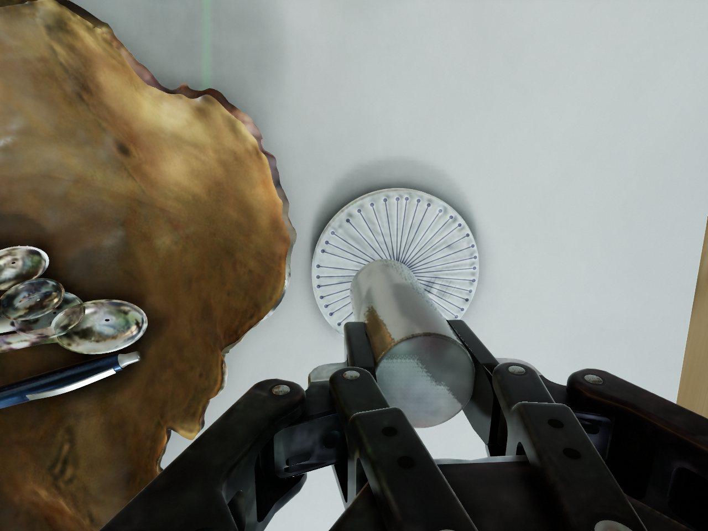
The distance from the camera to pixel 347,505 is 10.5 cm.
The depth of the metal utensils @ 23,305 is 24.6 cm.
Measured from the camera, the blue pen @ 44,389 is 25.1 cm away.
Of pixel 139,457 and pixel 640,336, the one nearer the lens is pixel 139,457.
